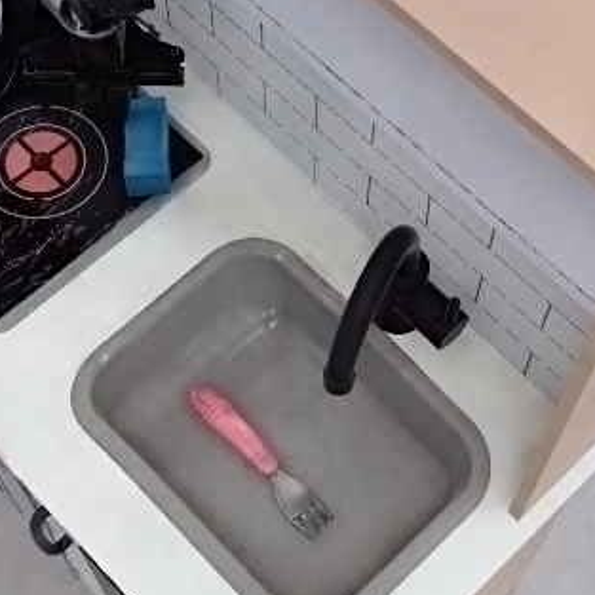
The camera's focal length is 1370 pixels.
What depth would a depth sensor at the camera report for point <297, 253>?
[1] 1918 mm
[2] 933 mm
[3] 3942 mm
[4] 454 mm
2
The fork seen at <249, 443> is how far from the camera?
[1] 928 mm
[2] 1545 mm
1
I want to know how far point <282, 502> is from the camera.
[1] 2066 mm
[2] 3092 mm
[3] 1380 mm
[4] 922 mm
4
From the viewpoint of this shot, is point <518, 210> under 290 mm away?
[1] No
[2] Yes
1
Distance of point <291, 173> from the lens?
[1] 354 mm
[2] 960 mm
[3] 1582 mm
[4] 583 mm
2
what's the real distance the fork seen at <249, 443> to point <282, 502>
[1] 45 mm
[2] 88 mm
1
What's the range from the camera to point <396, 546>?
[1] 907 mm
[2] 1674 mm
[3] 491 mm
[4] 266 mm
1
